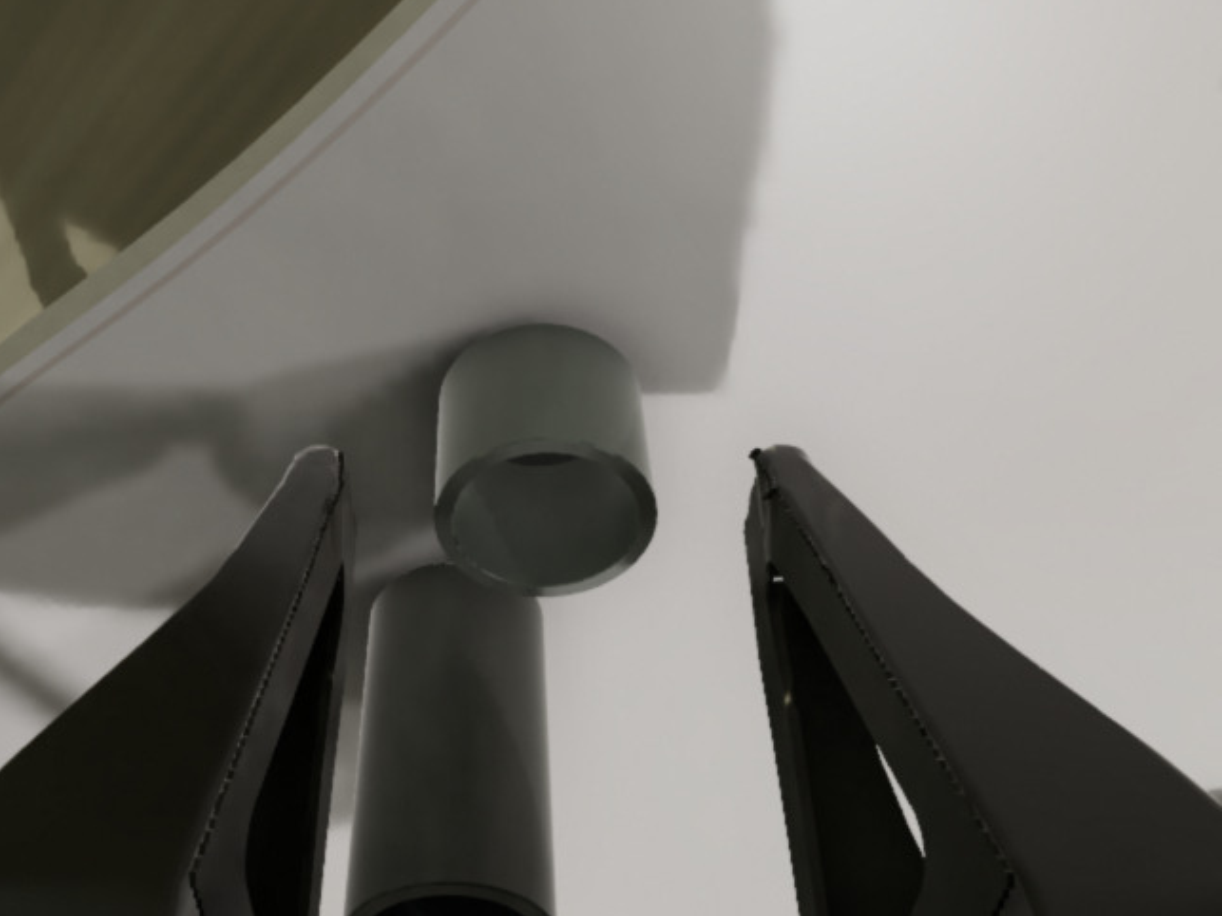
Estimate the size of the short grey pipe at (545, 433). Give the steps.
True size ≈ 3.3 cm
Edges: (545, 323), (545, 596)
Apparent size = 596 - 323 = 273 px
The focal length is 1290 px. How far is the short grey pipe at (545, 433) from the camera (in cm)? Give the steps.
Depth = focal length × true size / apparent size = 1290 × 3.3 / 273 = 15.6 cm
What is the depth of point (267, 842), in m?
0.13
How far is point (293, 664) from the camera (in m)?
0.11
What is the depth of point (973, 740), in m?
0.09
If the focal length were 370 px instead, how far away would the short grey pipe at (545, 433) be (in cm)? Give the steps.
Depth = focal length × true size / apparent size = 370 × 3.3 / 273 = 4.5 cm
